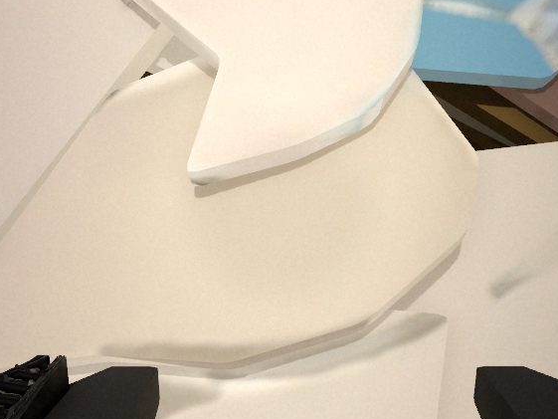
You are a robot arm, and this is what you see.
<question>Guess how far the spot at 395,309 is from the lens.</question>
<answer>about 8.9 inches</answer>
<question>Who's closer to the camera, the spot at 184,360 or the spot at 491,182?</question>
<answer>the spot at 184,360</answer>
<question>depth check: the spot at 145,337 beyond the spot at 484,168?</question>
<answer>no</answer>
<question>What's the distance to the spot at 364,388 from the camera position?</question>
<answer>about 8.2 inches</answer>
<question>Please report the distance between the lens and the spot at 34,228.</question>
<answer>about 8.8 inches</answer>
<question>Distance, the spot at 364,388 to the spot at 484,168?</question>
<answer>about 4.0 inches</answer>
